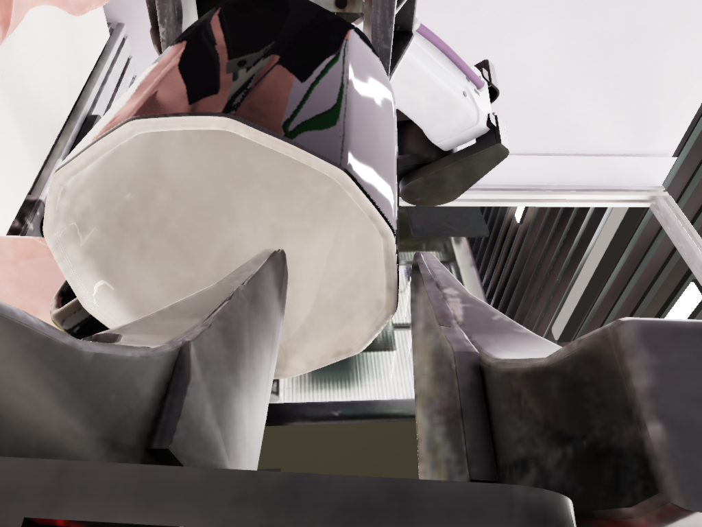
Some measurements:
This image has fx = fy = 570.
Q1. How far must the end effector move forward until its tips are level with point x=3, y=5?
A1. 29.0 cm.

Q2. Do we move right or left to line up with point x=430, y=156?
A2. Right.

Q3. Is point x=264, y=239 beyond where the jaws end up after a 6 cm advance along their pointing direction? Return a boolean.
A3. False

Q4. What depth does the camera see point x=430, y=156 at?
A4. 54.1 cm.

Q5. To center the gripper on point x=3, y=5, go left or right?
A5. Left.

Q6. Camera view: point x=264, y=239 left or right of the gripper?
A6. Left.

